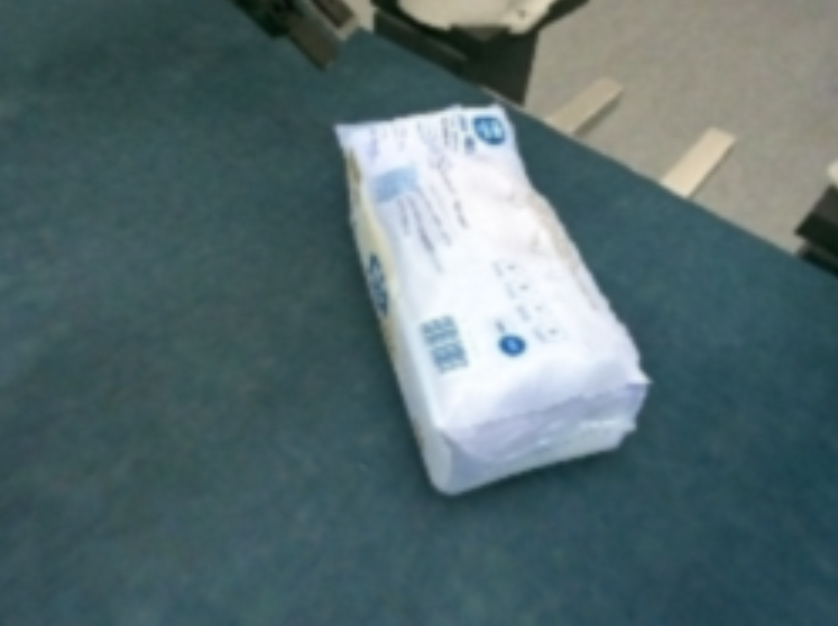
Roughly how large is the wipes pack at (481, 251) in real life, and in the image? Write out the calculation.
Actual span ≈ 21.6 cm
Edges: (437, 111), (549, 463)
Span in pixels = √((549 - 437)² + (463 - 111)²) = 369 px
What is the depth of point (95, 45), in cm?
58.8
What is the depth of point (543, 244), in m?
0.294
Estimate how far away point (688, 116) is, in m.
1.816
